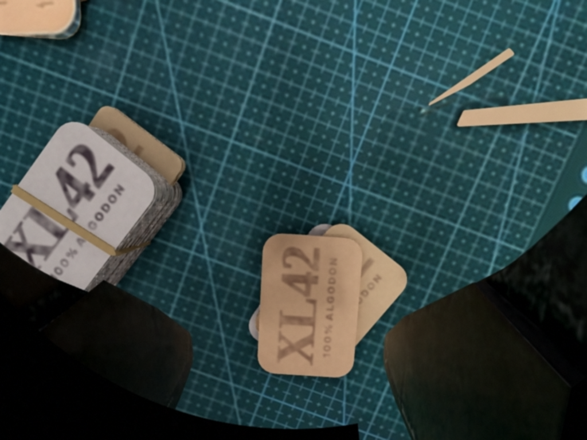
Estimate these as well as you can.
The camera sees pixel <90, 235> at a depth of twelve centimetres.
The distance separating pixel <220, 223> and the loose offcut @ <567, 114> is roughly fourteen centimetres.
A string stretched from pixel <246, 355> to pixel <126, 209> would measure eight centimetres.
The estimated depth of pixel <332, 189> from the camera is fourteen centimetres.
Seen from the camera, the loose offcut @ <567, 114> lies at a depth of thirteen centimetres.
The 3D distance between pixel <90, 235> and pixel <332, 189> comes to nine centimetres.
The z-distance from the camera to pixel <246, 355> is fifteen centimetres.
Looking through the camera, pixel <329, 420> is about fifteen centimetres away.
